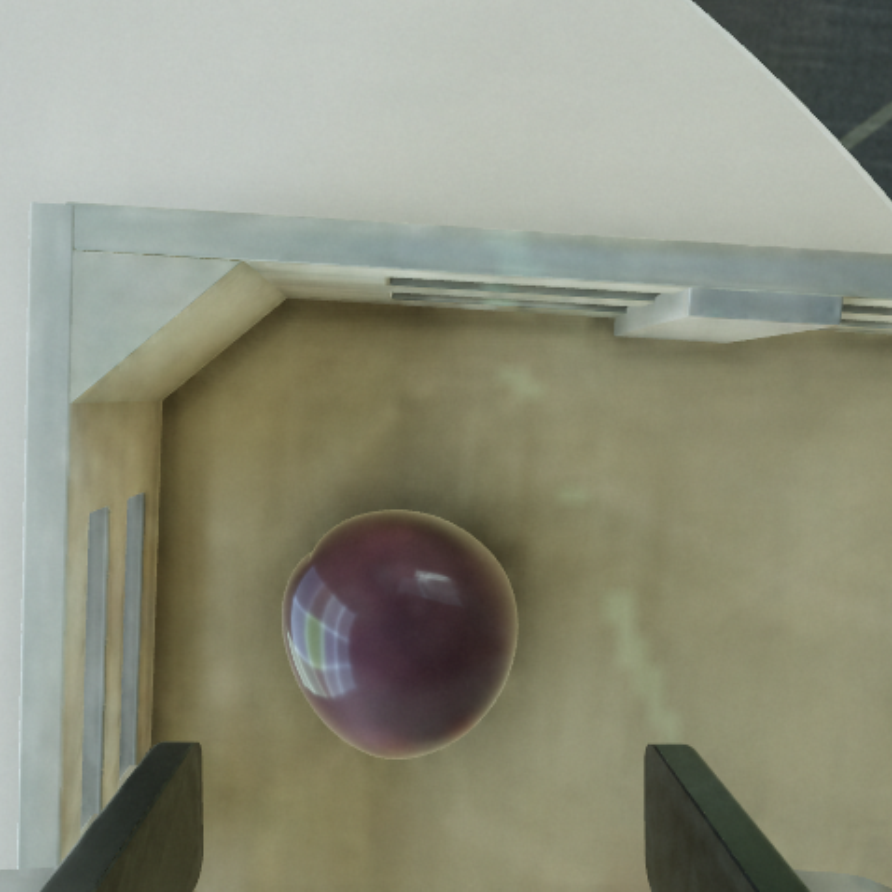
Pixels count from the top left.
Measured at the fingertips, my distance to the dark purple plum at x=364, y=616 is 3 cm.
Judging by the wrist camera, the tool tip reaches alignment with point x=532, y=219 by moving up.
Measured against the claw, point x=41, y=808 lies left.
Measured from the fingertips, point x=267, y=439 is 10 cm away.
